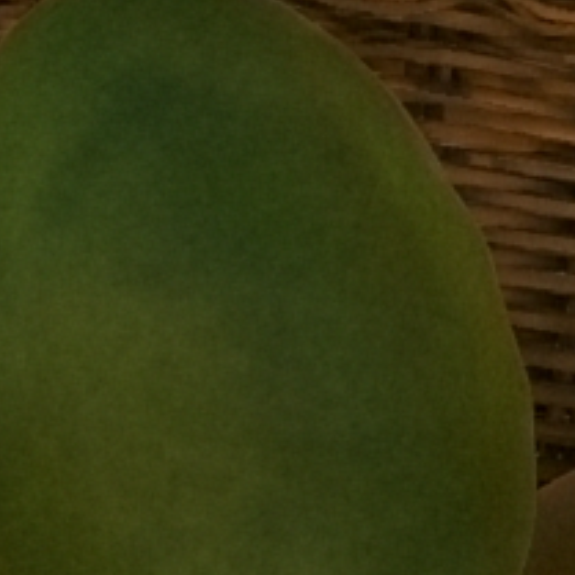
<question>Need depth of the point at (345,488) from the camera. Report lengths in centimeters. Format: JSON</question>
<answer>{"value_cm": 11.3}</answer>
<question>Length of the straight line joining the point at (345,488) and the green fruit at (306,513), in centimeters? Format: JSON</question>
<answer>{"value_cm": 0.4}</answer>
<question>What's the distance to the green fruit at (306,513) from the camera position, in centimeters? Format: JSON</question>
<answer>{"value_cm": 11.2}</answer>
<question>What's the distance from my viewpoint to the point at (279,199), in centimeters? Format: JSON</question>
<answer>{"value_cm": 11.5}</answer>
<question>For this image, determine the depth of the point at (182,26). Report lengths in centimeters. Format: JSON</question>
<answer>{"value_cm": 12.4}</answer>
<question>the depth at the point at (199,202), in centimeters? Format: JSON</question>
<answer>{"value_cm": 11.4}</answer>
